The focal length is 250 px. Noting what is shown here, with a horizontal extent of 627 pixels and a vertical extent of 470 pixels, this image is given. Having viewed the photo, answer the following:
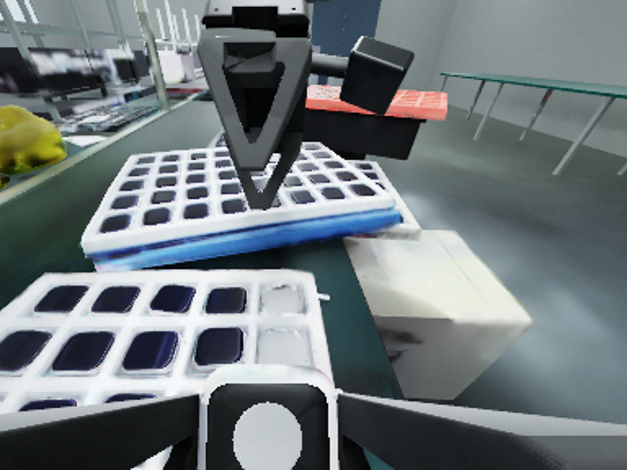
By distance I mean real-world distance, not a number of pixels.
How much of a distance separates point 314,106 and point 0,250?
75.6 centimetres

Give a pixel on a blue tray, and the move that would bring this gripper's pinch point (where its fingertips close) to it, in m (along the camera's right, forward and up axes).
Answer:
[324,229], offset (0.028, 0.310, 0.071)

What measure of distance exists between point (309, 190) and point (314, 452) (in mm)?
392

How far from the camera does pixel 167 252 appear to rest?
311 millimetres

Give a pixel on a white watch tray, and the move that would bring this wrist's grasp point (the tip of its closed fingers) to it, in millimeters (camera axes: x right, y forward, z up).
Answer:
[283,333], offset (-17, 161, -37)

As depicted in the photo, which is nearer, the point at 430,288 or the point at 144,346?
the point at 144,346

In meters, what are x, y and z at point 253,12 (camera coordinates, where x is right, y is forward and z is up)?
(-0.037, 0.143, 0.133)

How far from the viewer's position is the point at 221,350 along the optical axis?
211 mm

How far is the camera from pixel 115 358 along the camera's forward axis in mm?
188

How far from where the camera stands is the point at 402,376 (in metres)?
0.855

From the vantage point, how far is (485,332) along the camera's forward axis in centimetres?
71.9

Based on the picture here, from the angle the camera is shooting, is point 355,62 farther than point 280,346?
No

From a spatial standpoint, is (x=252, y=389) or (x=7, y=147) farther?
(x=7, y=147)

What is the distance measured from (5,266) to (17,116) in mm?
536

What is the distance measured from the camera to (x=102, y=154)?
0.706 metres

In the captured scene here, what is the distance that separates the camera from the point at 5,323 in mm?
192

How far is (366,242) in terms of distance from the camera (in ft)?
2.931

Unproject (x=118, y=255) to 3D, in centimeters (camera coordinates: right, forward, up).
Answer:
(-26.1, 28.8, -2.7)

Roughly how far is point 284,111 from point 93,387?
0.820 feet
